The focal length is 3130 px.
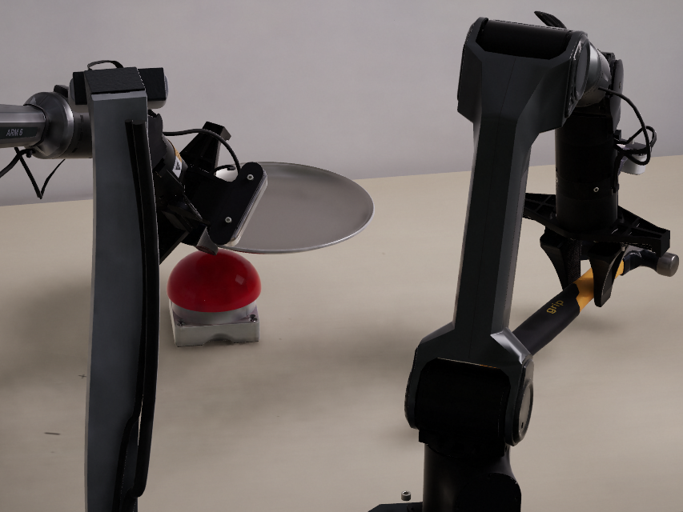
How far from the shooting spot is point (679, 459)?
2.80 metres

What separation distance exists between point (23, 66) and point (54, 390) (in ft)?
1.39

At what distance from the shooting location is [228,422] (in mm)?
2855

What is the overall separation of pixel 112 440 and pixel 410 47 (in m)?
0.89

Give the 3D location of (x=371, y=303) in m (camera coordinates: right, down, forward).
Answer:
(0.030, 0.047, 3.061)

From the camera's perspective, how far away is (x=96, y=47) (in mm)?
3184

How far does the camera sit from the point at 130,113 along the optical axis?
2347 millimetres

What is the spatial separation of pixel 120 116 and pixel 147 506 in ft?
1.64

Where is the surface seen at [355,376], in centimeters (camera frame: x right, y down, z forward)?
(1.4, 11.3, 293.3)

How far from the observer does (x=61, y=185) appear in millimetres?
3248

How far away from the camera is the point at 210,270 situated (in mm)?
2968

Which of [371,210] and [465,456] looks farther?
[371,210]

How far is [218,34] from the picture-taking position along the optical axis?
3203mm

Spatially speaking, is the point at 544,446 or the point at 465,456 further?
the point at 544,446

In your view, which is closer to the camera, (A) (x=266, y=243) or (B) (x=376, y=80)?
(A) (x=266, y=243)

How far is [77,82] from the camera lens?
238.3 cm

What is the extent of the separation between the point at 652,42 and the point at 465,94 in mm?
769
